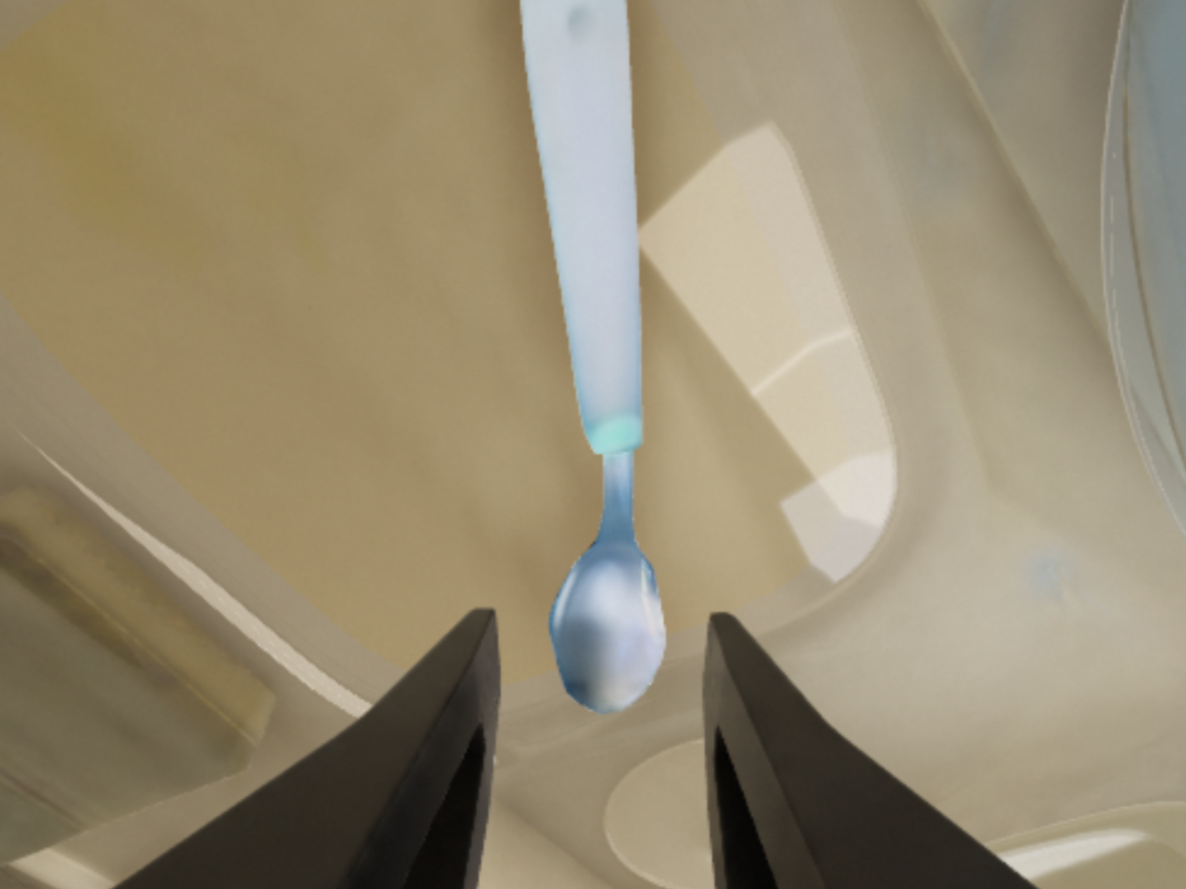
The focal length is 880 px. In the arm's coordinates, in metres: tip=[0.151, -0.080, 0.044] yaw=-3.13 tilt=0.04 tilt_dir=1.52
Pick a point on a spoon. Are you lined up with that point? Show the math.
Spoon: at (611, 596)
Going straight down, the gripper lands at: (609, 461)
Gap right in the image ≈ 0.001 m
Gap up in the image ≈ -0.039 m
Image right, in the arm's axes = (cos(yaw), sin(yaw)) = (cos(-3.13), sin(-3.13)) = (-1.000, -0.012)
Image up, in the arm's axes = (-sin(yaw), cos(yaw)) = (0.012, -1.000)
Move = gap right * image right + gap up * image up = 0.001 * (-1.000, -0.012) + (-0.039) * (0.012, -1.000) = (-0.001, 0.039) m
New position = tip + move = (0.151, -0.080) + (-0.001, 0.039) = (0.150, -0.041) m
Distance to move = sqrt((-0.001)^2 + 0.039^2) = 0.039 m
Lined up (within 0.02 m)? 0.039 >= 0.02, so no
